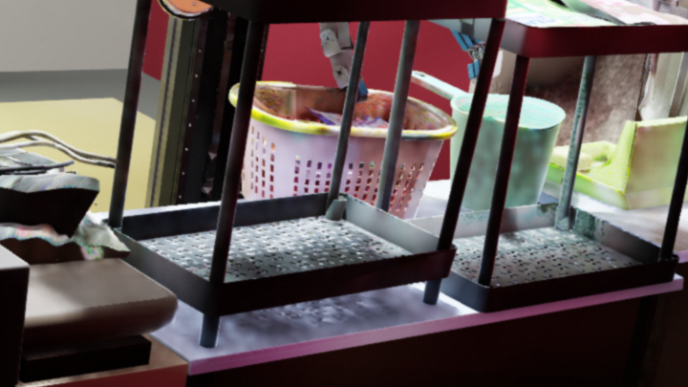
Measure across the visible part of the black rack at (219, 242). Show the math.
Real size ~ 37.6 cm
Edges: (119, 131), (468, 176)
Apparent size = sqrt((468 - 119)**2 + (176 - 131)**2) = 352 px
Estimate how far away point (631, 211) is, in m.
2.361
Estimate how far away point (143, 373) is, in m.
1.674
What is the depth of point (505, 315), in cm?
199.8
